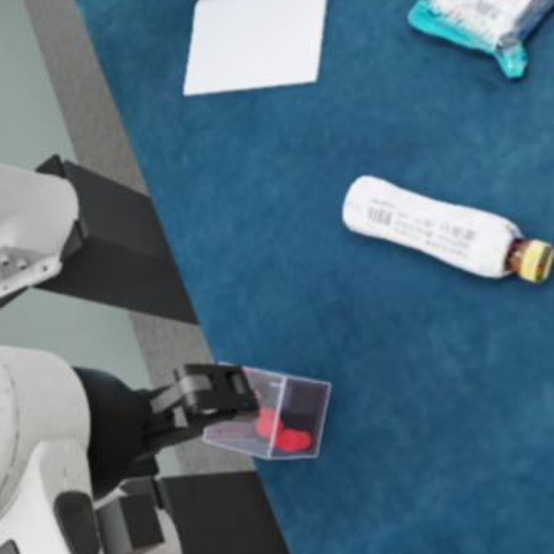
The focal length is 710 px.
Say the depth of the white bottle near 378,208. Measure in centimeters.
75.2

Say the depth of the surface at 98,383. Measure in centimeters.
40.6

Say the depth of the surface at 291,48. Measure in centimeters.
92.4

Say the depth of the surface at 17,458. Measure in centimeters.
33.3

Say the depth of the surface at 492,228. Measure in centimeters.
68.7

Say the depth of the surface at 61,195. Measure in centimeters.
105.0

